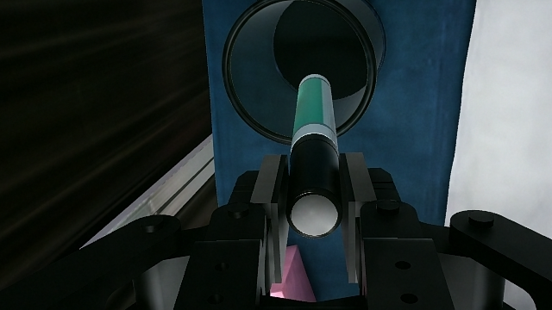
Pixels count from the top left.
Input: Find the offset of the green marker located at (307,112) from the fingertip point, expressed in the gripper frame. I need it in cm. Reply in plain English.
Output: Roughly 0.3 cm to the left, 1.0 cm up and 5.2 cm forward.
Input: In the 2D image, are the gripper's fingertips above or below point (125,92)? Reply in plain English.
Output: The gripper's fingertips appear below point (125,92) in the 2D image.
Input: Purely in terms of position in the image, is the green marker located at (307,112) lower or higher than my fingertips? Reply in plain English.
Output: In the image, the green marker located at (307,112) appears higher than the fingertips.
